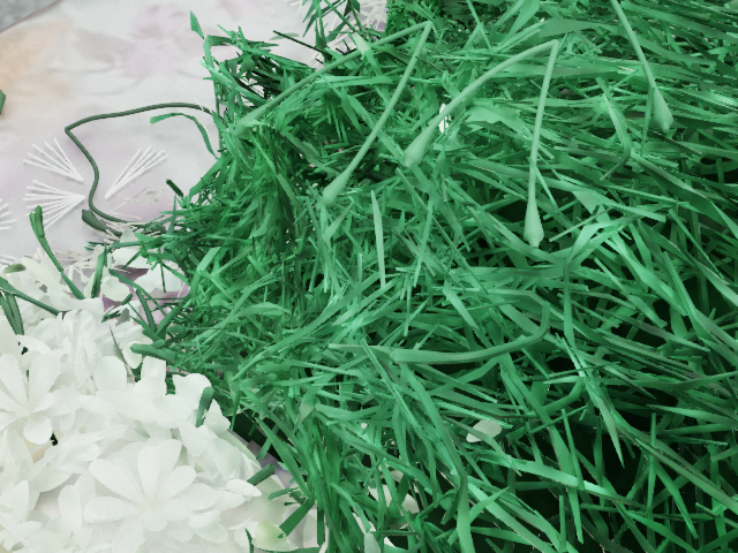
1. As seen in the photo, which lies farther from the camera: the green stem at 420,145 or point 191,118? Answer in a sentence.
Point 191,118 sits farther back.
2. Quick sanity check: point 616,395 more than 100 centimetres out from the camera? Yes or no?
No
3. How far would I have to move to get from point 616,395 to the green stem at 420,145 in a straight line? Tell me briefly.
8 centimetres or so.
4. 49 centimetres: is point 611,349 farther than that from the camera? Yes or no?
No
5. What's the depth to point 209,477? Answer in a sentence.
It's about 44 centimetres away.
